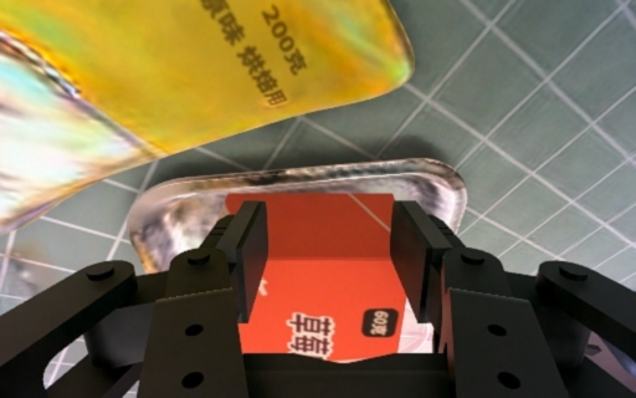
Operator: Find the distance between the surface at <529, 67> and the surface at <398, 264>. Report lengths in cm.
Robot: 12 centimeters
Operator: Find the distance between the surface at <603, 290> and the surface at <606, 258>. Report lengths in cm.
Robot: 28 centimeters
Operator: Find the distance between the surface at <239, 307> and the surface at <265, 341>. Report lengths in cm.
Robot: 9 centimeters
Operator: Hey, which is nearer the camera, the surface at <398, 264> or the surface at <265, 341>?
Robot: The surface at <398, 264>
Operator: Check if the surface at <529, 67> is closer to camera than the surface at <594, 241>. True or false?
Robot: True
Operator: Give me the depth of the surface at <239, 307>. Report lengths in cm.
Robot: 9 centimeters
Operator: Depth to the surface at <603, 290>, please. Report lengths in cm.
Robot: 7 centimeters
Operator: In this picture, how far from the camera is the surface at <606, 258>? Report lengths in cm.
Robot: 28 centimeters
